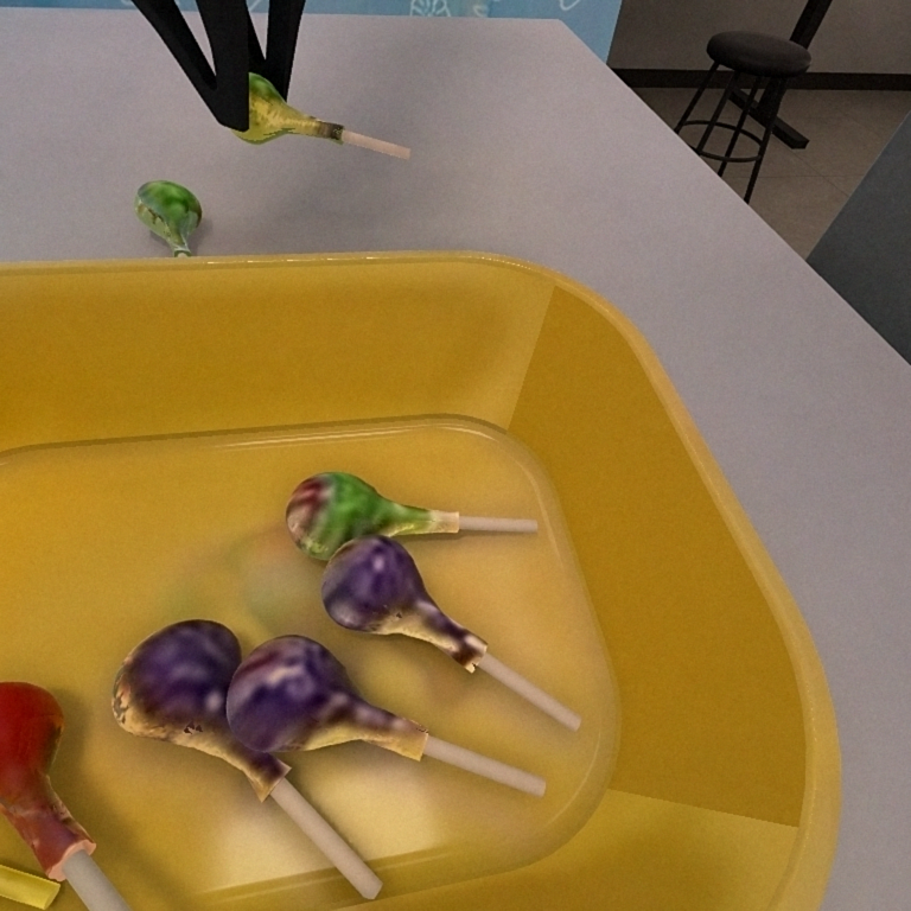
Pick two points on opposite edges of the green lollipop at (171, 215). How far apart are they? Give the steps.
Real size ≈ 2.8 cm
Endpoints: (154, 231), (194, 195)
Size in pixels = √((194 - 154)² + (231 - 195)²) = 54 px
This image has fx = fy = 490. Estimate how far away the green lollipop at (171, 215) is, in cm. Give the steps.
Distance from the camera = focal length × real size / size in pixels = 490 × 2.8 / 54 = 25.4 cm
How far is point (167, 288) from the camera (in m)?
0.141
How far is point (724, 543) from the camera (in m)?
0.102
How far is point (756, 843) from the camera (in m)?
0.076
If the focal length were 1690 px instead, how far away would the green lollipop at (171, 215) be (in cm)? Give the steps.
Distance from the camera = focal length × real size / size in pixels = 1690 × 2.8 / 54 = 87.6 cm
